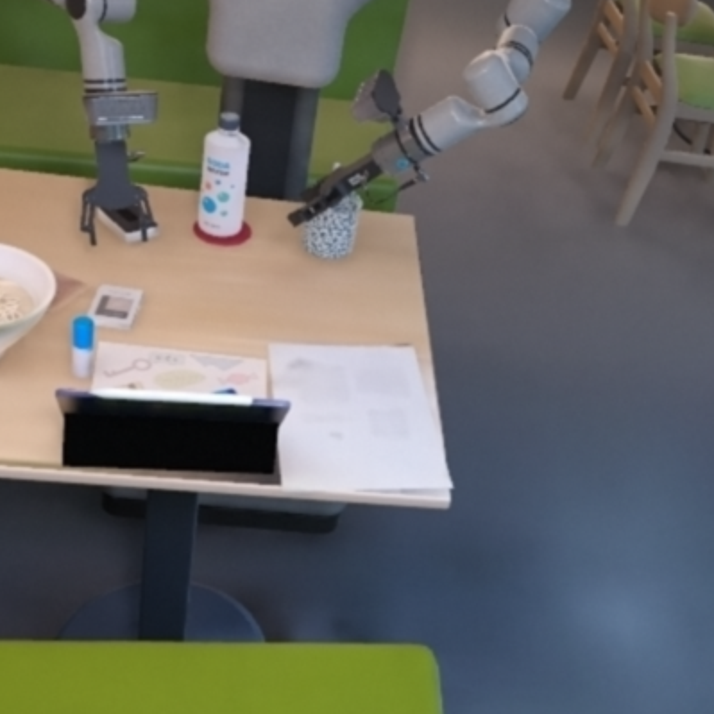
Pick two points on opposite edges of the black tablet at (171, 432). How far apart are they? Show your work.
Physical size ≈ 24.5 cm
Edge pixels: (62, 427), (277, 437)
Apparent size = sqrt((277 - 62)^2 + (437 - 427)^2) = 215 px
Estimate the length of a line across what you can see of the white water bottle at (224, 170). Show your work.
Physical size ≈ 16.9 cm
Edge pixels: (218, 235), (228, 131)
Apparent size = sqrt((228 - 218)^2 + (235 - 131)^2) = 104 px
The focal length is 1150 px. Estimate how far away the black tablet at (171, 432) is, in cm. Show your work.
Depth = focal length * physical size / apparent size = 1150 * 24.5 / 215 = 131.0 cm
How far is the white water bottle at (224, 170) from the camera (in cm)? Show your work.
Depth = focal length * physical size / apparent size = 1150 * 16.9 / 104 = 186.9 cm
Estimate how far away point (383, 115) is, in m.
1.477
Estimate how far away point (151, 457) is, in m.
1.355
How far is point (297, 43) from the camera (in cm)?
177.4
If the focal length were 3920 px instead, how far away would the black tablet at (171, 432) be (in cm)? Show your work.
Depth = focal length * physical size / apparent size = 3920 * 24.5 / 215 = 446.7 cm
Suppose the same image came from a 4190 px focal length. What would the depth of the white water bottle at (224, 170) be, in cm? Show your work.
Depth = focal length * physical size / apparent size = 4190 * 16.9 / 104 = 680.9 cm
